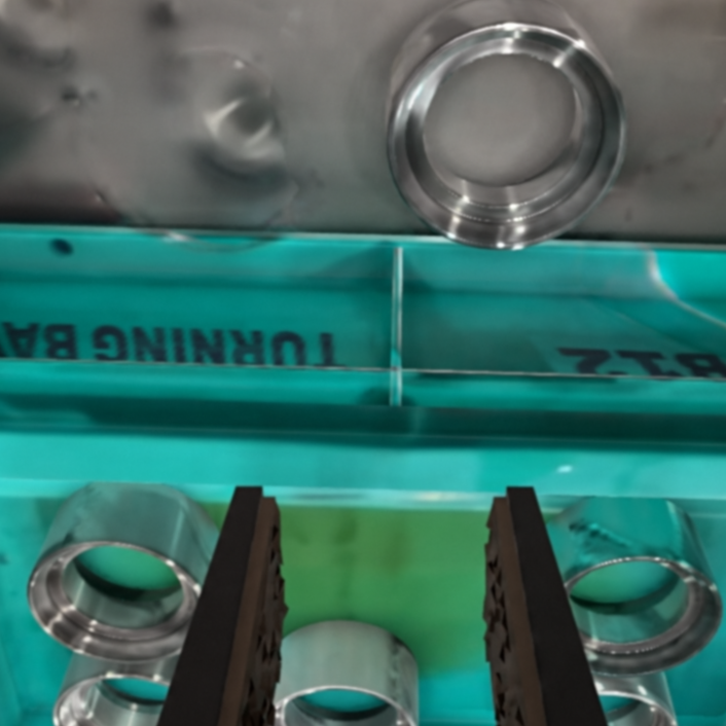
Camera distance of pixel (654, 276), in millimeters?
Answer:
Roughly 340 mm
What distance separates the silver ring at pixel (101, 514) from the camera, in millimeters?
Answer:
Roughly 402 mm
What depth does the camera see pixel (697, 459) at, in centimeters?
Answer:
Roughly 24 cm
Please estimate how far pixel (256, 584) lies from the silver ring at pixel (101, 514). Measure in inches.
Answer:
Roughly 11 in
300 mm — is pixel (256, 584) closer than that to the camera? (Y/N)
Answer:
Y
